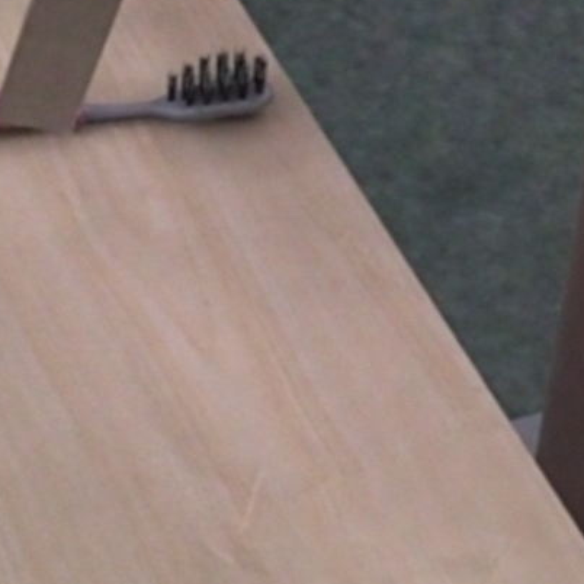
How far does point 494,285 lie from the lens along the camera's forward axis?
5.384 ft

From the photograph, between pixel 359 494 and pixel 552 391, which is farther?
pixel 552 391

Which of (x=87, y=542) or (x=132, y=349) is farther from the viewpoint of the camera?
(x=132, y=349)

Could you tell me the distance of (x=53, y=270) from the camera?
30.71 inches

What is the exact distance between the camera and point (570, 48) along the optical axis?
1.80 meters

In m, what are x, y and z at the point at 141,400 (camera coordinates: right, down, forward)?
(-0.040, 0.028, 0.747)

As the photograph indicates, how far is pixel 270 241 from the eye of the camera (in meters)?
0.79

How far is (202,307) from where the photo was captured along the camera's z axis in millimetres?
773

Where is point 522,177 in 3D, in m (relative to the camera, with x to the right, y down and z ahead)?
(0.139, -0.069, 1.710)

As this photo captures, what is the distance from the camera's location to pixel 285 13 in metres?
1.81

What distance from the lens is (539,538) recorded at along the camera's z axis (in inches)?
28.34

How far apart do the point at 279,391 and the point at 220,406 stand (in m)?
0.02

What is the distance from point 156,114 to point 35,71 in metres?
0.07

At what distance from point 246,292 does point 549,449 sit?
415mm

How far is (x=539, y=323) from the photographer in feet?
5.32

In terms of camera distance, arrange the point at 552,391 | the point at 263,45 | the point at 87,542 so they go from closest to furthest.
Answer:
1. the point at 87,542
2. the point at 263,45
3. the point at 552,391

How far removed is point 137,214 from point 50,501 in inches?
4.34
